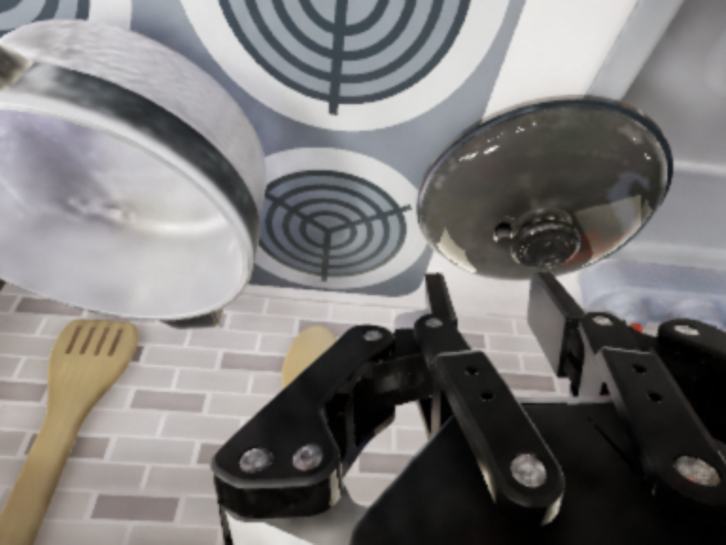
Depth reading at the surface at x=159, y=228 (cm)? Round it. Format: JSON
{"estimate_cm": 25}
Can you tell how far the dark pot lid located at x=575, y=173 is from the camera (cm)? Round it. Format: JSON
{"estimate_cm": 19}
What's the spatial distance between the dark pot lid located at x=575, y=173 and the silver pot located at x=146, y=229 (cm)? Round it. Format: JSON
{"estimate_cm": 22}
